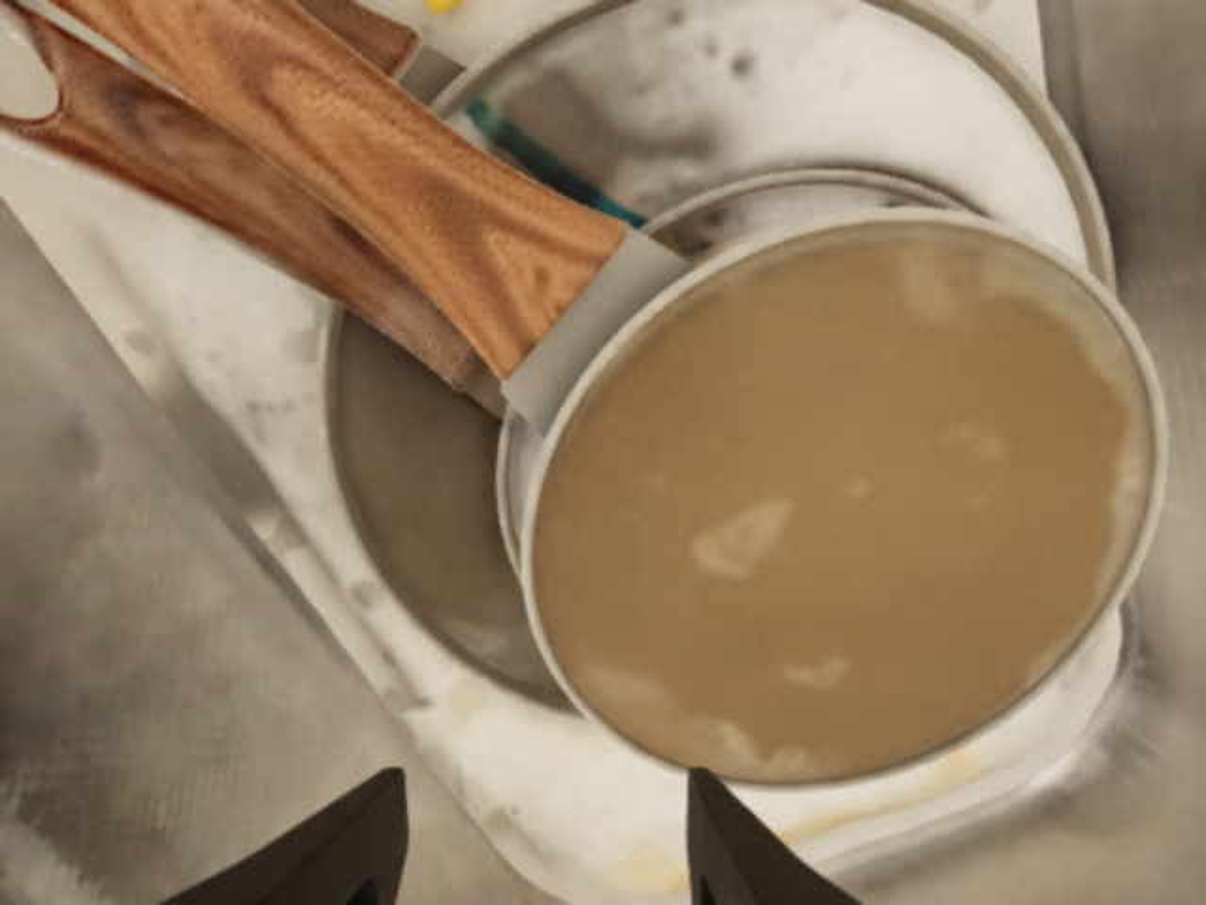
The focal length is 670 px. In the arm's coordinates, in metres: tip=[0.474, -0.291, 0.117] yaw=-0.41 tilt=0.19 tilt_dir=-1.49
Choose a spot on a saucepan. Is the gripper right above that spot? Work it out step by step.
Saucepan: pixel (918, 525)
Spot straight below the gripper: (543, 555)
Gap right in the image ~ 0.101 m
Gap up in the image ~ 0.004 m
Image right, in the arm's axes = (cos(yaw), sin(yaw)) = (cos(-0.41), sin(-0.41)) = (0.917, -0.399)
Image up, in the arm's axes = (-sin(yaw), cos(yaw)) = (0.399, 0.917)
Move = gap right * image right + gap up * image up = 0.101 * (0.917, -0.399) + 0.004 * (0.399, 0.917) = (0.094, -0.037) m
Target = tip + move = (0.474, -0.291) + (0.094, -0.037) = (0.568, -0.328) m
Distance to move = sqrt(0.094**2 + (-0.037)**2) = 0.101 m
Lined up (within 0.02 m)? 0.101 >= 0.02, so no
